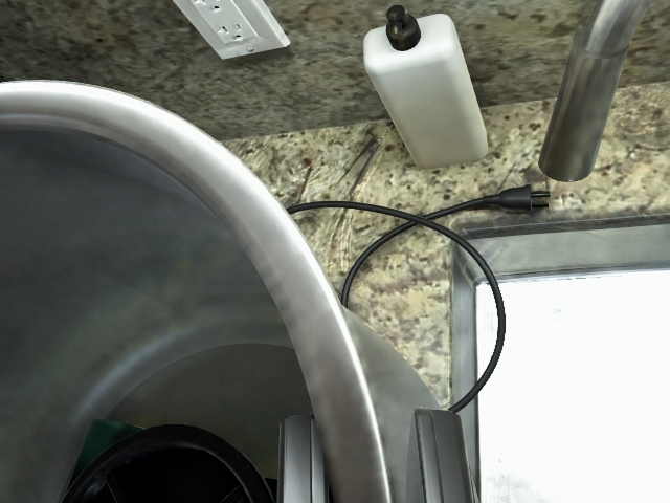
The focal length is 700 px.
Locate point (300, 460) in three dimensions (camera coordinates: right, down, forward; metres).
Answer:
(-0.005, 0.029, 0.098)

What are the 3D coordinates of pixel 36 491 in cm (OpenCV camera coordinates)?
(-11.4, 9.2, 26.5)

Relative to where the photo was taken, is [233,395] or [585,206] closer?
[233,395]

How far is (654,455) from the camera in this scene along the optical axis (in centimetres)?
68.0

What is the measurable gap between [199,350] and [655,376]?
58.6cm

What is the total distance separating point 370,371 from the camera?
0.141 metres

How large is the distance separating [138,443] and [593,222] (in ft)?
1.653

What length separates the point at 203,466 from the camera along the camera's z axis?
0.746 ft

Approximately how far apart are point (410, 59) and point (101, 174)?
0.407m

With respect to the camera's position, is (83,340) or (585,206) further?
(585,206)

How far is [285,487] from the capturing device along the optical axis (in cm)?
9.4

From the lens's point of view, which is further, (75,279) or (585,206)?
(585,206)

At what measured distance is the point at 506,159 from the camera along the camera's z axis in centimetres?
67.1

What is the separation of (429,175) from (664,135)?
8.46 inches

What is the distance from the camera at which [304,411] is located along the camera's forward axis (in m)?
0.242

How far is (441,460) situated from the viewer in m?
0.097

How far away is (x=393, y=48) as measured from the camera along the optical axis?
21.08 inches
